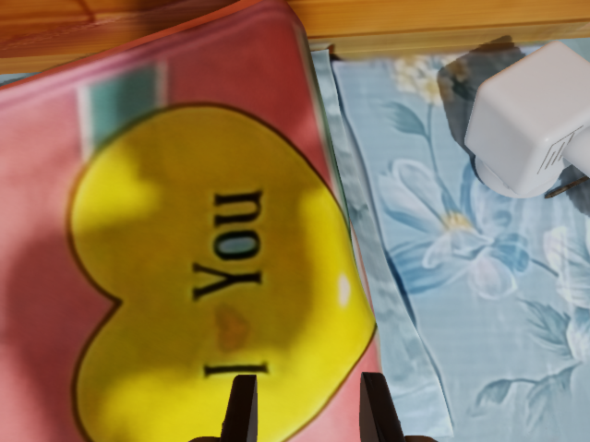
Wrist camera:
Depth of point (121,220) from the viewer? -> 40.7 cm
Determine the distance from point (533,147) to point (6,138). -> 43.4 cm
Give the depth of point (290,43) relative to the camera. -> 42.5 cm
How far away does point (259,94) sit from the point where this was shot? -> 40.1 cm
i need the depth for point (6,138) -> 40.4 cm
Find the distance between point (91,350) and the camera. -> 39.0 cm
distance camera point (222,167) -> 39.5 cm
